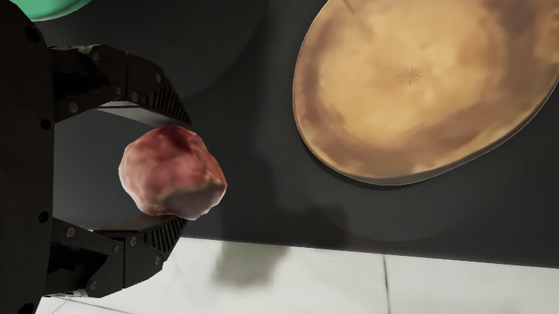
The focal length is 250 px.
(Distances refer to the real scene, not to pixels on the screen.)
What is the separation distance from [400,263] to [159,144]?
1.167 feet

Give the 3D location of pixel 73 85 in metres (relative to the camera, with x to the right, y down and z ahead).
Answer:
(-0.085, -0.029, 0.104)

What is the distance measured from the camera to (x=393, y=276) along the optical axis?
0.340 m

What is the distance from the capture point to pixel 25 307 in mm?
63

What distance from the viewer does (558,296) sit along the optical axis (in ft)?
0.929

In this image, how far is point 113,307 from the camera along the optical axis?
1.191 ft

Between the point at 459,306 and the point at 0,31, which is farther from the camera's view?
the point at 459,306

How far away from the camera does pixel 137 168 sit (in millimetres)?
151

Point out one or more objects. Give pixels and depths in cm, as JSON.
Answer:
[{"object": "meatball", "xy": [177, 158], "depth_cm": 15.7}]

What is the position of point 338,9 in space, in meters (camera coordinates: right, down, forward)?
(0.058, -0.145, 0.248)

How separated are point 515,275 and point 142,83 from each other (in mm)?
450

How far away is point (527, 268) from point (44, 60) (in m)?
0.485

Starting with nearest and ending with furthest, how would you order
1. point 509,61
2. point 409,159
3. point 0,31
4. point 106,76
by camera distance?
point 0,31 → point 106,76 → point 509,61 → point 409,159

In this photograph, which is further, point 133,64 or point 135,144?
point 135,144

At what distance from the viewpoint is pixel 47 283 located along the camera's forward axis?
0.279ft

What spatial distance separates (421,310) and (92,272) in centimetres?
33.2

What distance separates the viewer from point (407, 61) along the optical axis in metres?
0.248

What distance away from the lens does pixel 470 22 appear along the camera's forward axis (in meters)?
0.223
